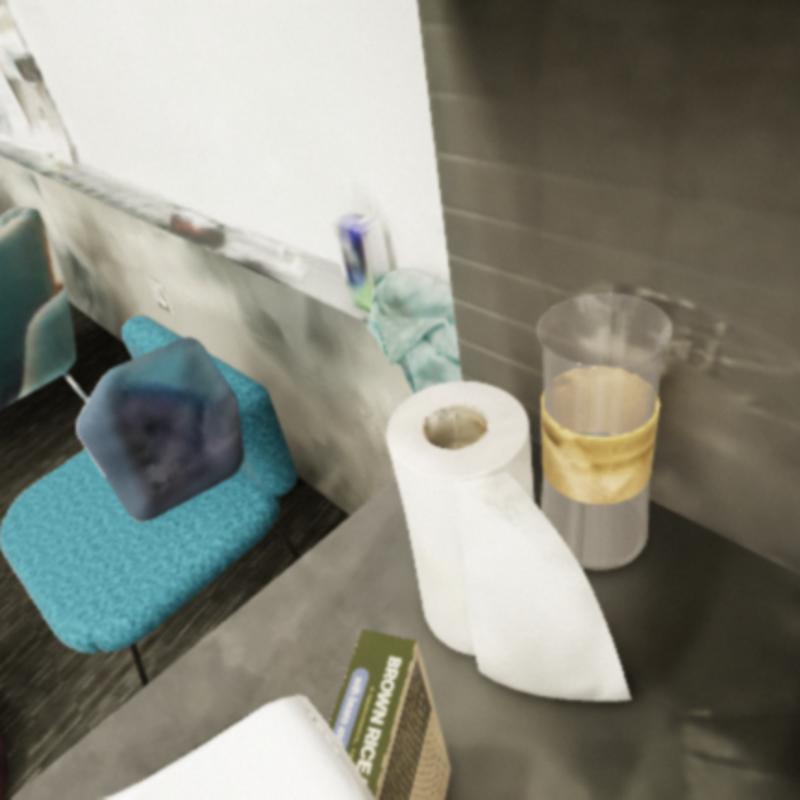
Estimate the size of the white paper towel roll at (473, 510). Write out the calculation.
True span ≈ 23.6 cm
Endpoints: (427, 388), (544, 695)
Apparent span = √((544 − 427)² + (695 − 388)²) = 329 px
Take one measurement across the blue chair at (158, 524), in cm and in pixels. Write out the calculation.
True span ≈ 55.2 cm
Endpoints: (80, 651), (251, 377)
Apparent span = √((251 − 80)² + (651 − 377)²) = 323 px
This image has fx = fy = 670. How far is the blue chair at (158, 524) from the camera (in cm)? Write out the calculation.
Distance from the camera = focal length × true span / apparent span = 670 × 55.2 / 323 = 114.5 cm
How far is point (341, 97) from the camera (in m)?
0.843
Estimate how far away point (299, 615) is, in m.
0.589
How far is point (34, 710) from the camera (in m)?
1.560
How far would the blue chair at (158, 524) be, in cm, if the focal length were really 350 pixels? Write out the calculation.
Distance from the camera = focal length × true span / apparent span = 350 × 55.2 / 323 = 59.8 cm
